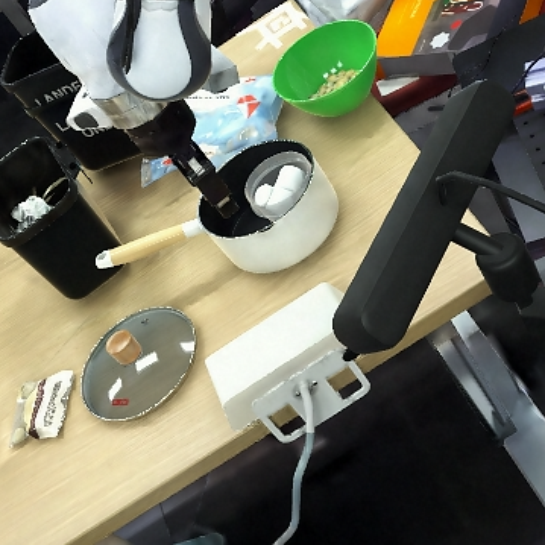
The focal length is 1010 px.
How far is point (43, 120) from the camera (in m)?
1.51
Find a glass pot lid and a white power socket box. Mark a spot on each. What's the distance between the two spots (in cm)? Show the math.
Glass pot lid: at (135, 371), depth ~ 124.0 cm
White power socket box: at (290, 348), depth ~ 110.0 cm
Offset in the image plane ~ 19.0 cm
Depth offset = 124.0 - 110.0 = 14.0 cm
Total distance = sqrt(offset in the image plane**2 + depth offset**2) = sqrt(19.0**2 + 14.0**2) = 23.6 cm
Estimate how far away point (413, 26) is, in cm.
169.3
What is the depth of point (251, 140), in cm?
138.0
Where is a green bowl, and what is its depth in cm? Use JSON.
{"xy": [295, 78], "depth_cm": 144.8}
